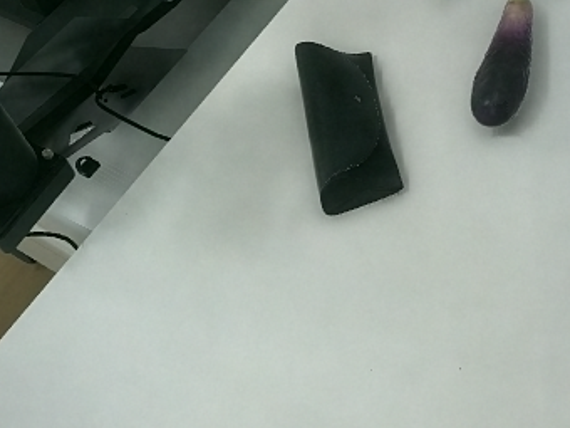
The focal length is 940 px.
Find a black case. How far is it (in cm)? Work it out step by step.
Pixel: (336, 138)
Edge pixels: (308, 131), (383, 112)
Apparent size = sqrt((383 - 308)^2 + (131 - 112)^2) = 77 px
Actual size ≈ 7.1 cm
Depth = focal length * actual size / apparent size = 940 * 7.1 / 77 = 86.7 cm
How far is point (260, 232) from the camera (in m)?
0.80
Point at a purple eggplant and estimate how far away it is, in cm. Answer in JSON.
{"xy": [502, 71], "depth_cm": 79.8}
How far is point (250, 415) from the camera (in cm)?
69.7
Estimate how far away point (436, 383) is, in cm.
68.4
